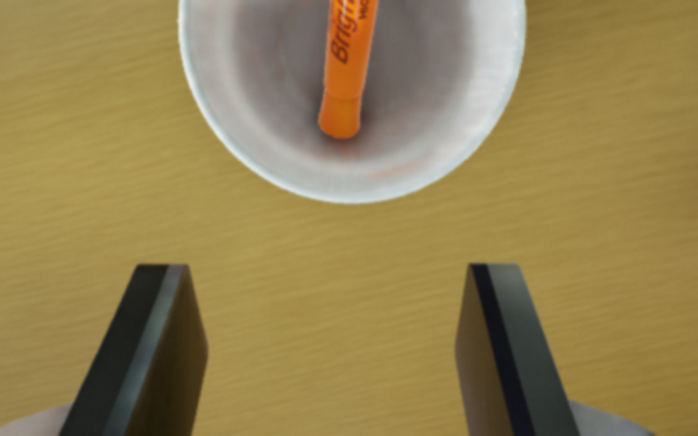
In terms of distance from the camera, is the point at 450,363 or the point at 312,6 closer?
the point at 312,6

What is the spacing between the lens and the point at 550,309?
0.316m

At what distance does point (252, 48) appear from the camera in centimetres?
26.5

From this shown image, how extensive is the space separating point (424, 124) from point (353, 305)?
10.7 cm

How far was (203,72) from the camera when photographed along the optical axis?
201 mm

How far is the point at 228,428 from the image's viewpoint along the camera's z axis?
1.063 ft

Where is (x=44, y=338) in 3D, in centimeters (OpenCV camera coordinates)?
(-16.5, 6.5, 31.0)

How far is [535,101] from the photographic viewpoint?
0.958ft

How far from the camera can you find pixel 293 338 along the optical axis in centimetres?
31.4

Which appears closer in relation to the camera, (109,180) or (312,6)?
(312,6)

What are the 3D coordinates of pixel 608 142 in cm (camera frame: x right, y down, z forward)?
(13.5, -3.9, 29.8)

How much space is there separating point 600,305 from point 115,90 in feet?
0.919

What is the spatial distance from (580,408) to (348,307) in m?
0.244

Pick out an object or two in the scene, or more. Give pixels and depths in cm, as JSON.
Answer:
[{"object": "orange highlighter", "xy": [357, 21], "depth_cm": 21.5}]

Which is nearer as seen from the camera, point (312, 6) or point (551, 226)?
point (312, 6)

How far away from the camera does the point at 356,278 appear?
1.012 ft

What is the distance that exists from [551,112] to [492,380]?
248mm

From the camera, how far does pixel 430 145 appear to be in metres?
0.230
